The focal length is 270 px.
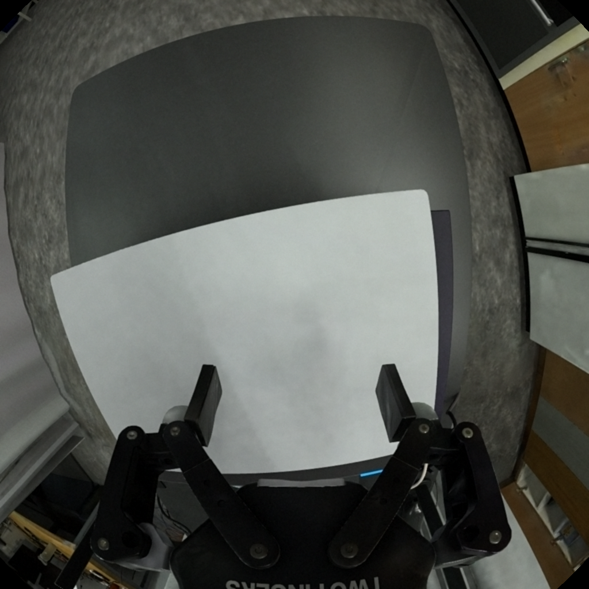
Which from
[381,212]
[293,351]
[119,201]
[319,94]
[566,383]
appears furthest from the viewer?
[566,383]

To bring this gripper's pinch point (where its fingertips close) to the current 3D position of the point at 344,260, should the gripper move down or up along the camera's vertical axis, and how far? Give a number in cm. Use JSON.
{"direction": "up", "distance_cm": 6.1}

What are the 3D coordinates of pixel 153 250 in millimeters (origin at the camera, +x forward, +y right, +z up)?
(182, -105, 33)

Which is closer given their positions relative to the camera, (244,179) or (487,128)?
(244,179)

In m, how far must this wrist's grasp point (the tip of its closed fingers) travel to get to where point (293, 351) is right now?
0.051

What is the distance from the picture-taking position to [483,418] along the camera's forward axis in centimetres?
127.9

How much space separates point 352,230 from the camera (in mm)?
177

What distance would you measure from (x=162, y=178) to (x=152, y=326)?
0.211 meters

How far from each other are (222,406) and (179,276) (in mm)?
115

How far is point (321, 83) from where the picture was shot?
10.60 inches

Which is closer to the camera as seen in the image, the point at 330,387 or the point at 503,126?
the point at 330,387

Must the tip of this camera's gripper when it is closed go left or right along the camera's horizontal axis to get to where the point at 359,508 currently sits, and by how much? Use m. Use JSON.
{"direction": "right", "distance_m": 0.017}

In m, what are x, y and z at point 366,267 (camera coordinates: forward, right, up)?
(0.183, 0.050, 0.019)

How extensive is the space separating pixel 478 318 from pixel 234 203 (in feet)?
4.362

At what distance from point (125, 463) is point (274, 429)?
16.2 centimetres

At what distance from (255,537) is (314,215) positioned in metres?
0.173

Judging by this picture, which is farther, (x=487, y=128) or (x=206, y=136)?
(x=487, y=128)

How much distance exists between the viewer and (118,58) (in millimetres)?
908

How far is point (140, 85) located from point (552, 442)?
2269 mm

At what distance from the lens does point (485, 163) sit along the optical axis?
98.8cm

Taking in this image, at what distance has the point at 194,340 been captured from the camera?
7.83 inches

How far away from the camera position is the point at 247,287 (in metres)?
0.188

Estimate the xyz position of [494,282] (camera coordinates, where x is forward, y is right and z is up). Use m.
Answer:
(1.109, 1.003, 0.059)

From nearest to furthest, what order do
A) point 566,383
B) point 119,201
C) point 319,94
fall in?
point 319,94, point 119,201, point 566,383

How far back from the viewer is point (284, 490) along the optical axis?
0.247ft

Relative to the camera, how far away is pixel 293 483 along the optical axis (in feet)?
0.256

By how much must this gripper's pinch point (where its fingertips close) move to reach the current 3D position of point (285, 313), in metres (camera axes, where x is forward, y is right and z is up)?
(0.044, -0.009, 0.025)
